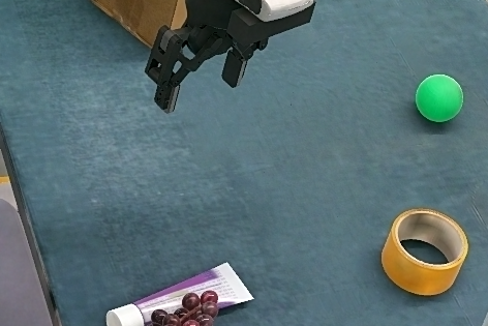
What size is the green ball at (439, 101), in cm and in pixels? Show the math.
True span ≈ 5.9 cm
Edge pixels: (439, 74), (439, 121)
Span in pixels = 121 - 74 = 47 px
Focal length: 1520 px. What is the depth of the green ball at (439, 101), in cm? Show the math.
Distance = focal length * true span / span in pixels = 1520 * 5.9 / 47 = 190.8 cm
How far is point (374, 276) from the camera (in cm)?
170.8
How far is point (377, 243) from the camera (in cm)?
174.4
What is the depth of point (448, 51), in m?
2.02
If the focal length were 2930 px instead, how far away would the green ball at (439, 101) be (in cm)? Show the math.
Distance = focal length * true span / span in pixels = 2930 * 5.9 / 47 = 367.8 cm
